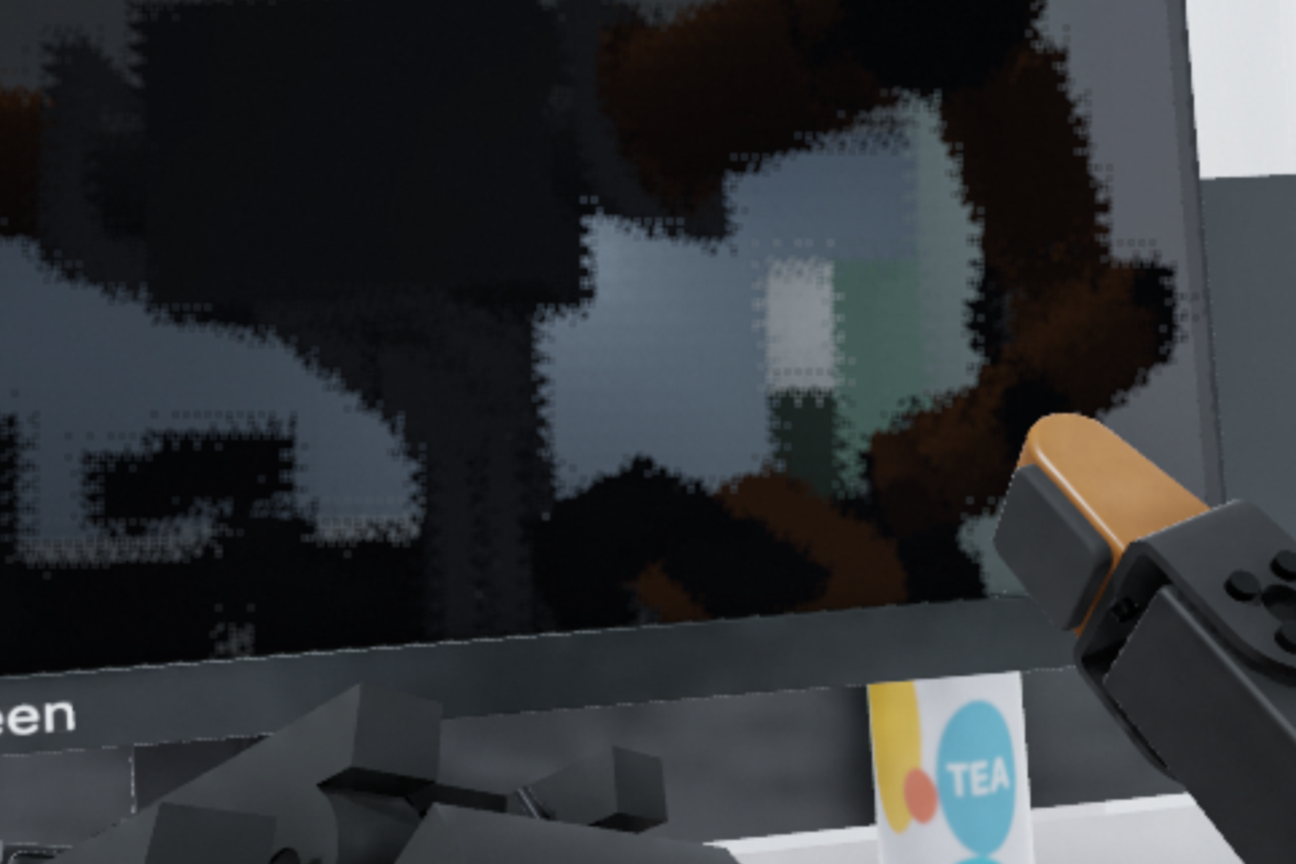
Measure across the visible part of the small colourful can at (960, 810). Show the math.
Actual span ~ 5.1 cm
Edges: (877, 817), (1029, 806)
Apparent span = sqrt((1029 - 877)**2 + (817 - 806)**2) = 152 px
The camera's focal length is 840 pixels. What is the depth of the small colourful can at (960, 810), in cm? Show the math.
Distance from the camera = focal length * actual span / apparent span = 840 * 5.1 / 152 = 28.2 cm
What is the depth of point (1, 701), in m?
0.20
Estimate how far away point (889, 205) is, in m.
0.22
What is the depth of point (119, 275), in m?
0.21
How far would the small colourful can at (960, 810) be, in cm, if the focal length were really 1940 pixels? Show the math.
Distance from the camera = focal length * actual span / apparent span = 1940 * 5.1 / 152 = 65.1 cm
